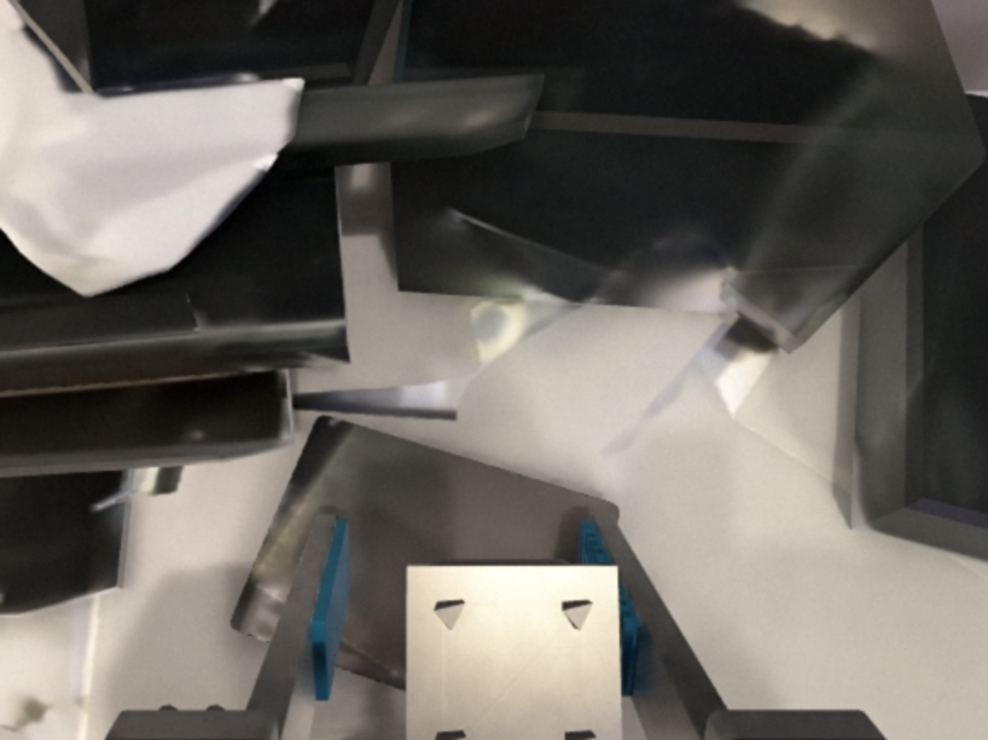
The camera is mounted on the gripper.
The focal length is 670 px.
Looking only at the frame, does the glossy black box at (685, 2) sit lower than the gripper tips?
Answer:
no
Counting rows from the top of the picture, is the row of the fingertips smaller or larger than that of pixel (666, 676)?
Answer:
smaller
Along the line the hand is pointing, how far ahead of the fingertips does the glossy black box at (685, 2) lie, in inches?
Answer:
1.9 inches
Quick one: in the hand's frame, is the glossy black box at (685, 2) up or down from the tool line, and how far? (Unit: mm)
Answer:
149 millimeters up
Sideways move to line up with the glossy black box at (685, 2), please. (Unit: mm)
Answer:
63 millimeters right
